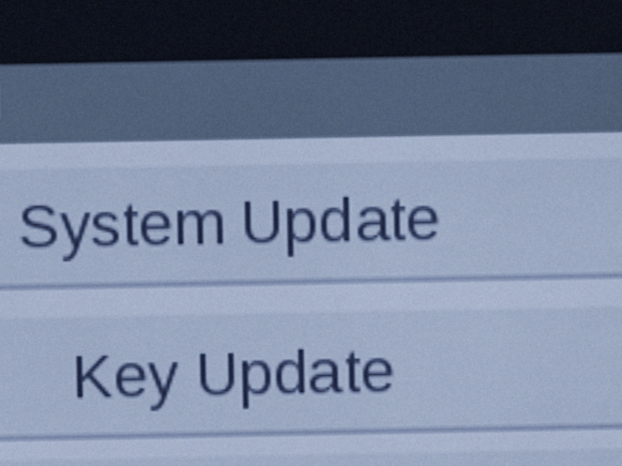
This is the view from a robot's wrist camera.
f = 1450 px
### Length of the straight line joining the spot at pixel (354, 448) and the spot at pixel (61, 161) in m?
0.024 m

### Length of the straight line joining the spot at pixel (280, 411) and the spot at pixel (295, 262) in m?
0.009 m

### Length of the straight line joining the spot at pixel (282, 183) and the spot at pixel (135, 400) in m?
0.016 m

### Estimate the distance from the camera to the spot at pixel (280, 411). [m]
0.086 m

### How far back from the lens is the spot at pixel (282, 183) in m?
0.086 m

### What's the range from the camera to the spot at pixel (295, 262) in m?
0.086 m

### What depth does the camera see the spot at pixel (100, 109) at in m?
0.085 m

